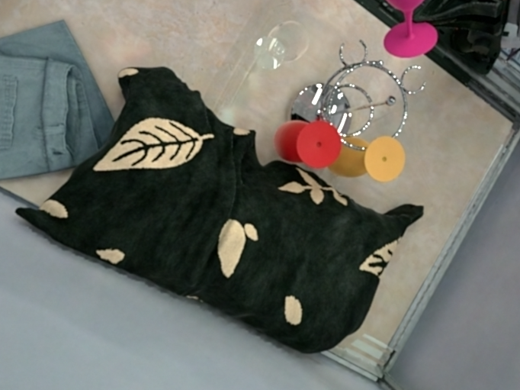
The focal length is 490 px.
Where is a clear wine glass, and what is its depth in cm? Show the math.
Location: (296, 39)
Endpoints: (272, 28), (290, 62)
Apparent span = sqrt((290 - 272)**2 + (62 - 28)**2) = 38 px
Physical span ~ 6.8 cm
Distance from the camera = focal length * physical span / apparent span = 490 * 6.8 / 38 = 87.7 cm
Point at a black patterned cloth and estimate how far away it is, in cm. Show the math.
Location: (158, 183)
Endpoints: (100, 148), (374, 296)
Apparent span = sqrt((374 - 100)**2 + (296 - 148)**2) = 311 px
Physical span ~ 57.3 cm
Distance from the camera = focal length * physical span / apparent span = 490 * 57.3 / 311 = 90.3 cm
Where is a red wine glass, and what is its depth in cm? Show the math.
Location: (289, 145)
Endpoints: (307, 123), (307, 165)
Apparent span = 165 - 123 = 42 px
Physical span ~ 7.0 cm
Distance from the camera = focal length * physical span / apparent span = 490 * 7.0 / 42 = 81.7 cm
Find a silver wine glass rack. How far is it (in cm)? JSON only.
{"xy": [306, 108], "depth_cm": 103.9}
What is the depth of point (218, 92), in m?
1.013
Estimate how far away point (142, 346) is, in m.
0.606
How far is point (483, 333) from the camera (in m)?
1.052
